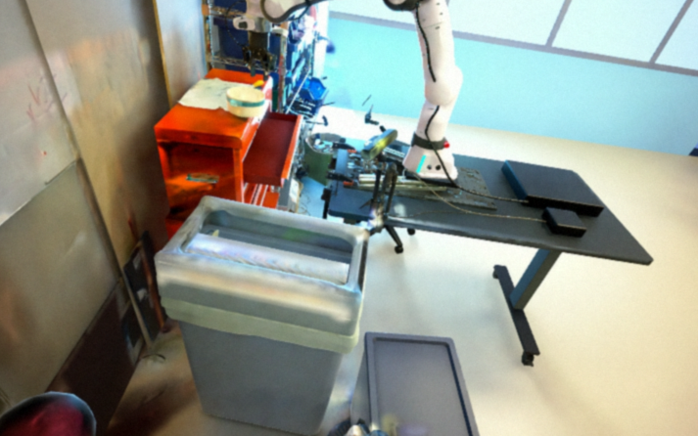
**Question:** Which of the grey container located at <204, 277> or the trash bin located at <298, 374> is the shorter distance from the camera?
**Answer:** The grey container

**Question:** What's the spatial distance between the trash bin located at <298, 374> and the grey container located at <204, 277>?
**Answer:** About 44.7 centimeters

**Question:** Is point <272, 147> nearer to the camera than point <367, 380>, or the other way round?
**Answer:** Point <367, 380>

